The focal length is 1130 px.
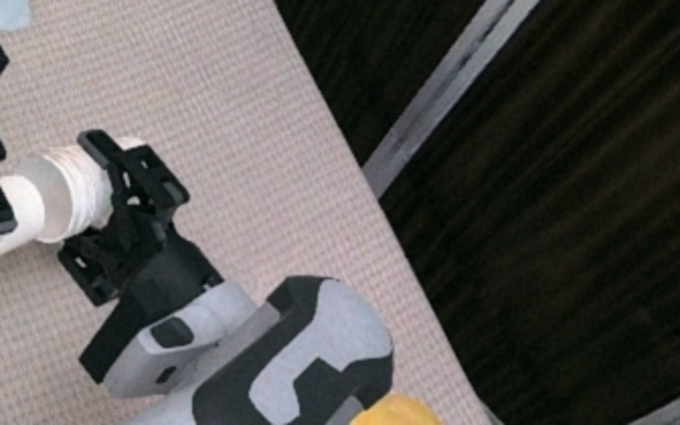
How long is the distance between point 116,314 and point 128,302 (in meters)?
0.018

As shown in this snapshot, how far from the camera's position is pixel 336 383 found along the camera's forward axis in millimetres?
660

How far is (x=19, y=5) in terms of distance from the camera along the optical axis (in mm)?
1155

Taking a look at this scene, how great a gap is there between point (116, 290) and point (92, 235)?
52 mm

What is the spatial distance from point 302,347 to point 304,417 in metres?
0.060

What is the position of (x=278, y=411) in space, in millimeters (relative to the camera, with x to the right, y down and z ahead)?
(-32, 103, 590)

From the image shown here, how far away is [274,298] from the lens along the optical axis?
2.411 feet

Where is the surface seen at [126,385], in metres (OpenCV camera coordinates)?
(-0.153, 0.124, 0.808)

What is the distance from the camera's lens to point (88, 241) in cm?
90.1

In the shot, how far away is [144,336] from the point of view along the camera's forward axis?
79.1 cm

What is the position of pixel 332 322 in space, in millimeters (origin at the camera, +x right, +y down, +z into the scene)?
(-5, 68, 704)

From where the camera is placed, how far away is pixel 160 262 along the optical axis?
2.784 feet

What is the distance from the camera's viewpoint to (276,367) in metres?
0.620

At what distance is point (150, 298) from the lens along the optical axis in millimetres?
799

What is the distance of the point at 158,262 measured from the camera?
848mm
